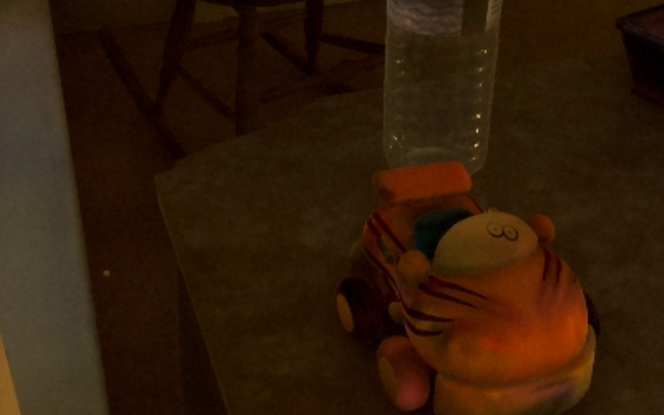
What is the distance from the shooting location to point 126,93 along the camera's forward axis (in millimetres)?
1867

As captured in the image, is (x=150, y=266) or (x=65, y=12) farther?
(x=65, y=12)

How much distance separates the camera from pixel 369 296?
0.386 metres

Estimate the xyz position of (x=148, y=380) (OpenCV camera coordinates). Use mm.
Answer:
(-240, 227, 1182)

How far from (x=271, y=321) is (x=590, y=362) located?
14.5 cm

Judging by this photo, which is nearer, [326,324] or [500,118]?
[326,324]

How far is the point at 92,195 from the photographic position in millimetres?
1548

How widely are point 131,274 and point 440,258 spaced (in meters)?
1.075

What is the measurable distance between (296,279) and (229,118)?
3.177ft

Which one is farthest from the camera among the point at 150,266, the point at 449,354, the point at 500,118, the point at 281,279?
the point at 150,266

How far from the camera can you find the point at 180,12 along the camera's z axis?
5.099 ft

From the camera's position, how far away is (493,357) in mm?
337

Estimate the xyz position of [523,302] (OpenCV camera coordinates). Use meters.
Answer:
(0.074, 0.037, 0.344)

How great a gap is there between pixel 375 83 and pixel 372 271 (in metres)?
1.517

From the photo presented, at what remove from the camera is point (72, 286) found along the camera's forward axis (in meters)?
0.507

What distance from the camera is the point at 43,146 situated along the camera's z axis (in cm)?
63.1

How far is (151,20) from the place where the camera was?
7.147 feet
